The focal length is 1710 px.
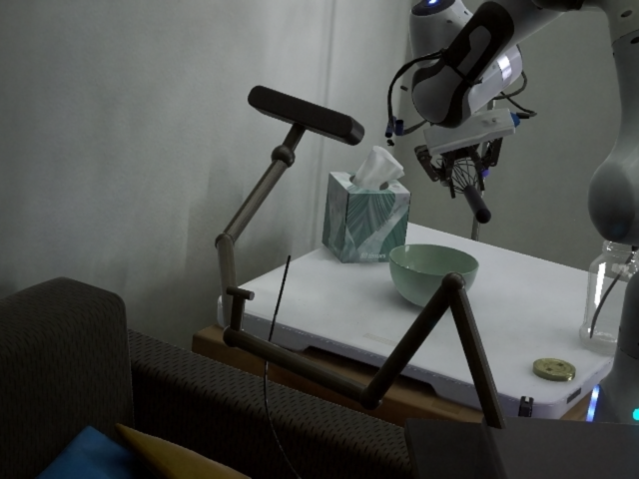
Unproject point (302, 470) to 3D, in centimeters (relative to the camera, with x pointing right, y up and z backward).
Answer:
(-2.5, -33.7, -249.2)

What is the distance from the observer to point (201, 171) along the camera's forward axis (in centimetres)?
302.0

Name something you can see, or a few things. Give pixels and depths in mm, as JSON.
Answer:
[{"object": "tissue box", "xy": [358, 238], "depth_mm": 2965}, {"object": "black whisk", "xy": [481, 217], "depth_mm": 2558}, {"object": "gold jar lid", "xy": [564, 373], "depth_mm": 2575}]

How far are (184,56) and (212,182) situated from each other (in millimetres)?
275

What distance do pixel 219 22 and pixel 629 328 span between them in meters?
1.188

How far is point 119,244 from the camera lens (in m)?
2.858

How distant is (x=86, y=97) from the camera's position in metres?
2.677

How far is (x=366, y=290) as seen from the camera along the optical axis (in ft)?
9.380

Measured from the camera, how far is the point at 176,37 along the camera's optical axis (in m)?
2.849

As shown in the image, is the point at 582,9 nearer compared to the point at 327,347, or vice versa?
the point at 582,9

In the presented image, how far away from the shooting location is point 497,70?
7.982 feet

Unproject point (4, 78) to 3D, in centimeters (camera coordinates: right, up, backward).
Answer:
(-45.9, 23.5, -249.6)

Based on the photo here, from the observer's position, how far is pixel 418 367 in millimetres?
2576

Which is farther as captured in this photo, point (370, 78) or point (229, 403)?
point (370, 78)

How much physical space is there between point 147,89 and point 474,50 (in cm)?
70.4

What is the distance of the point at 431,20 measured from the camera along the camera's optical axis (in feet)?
8.085

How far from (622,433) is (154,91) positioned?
4.469 feet

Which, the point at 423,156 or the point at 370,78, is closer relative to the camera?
the point at 423,156
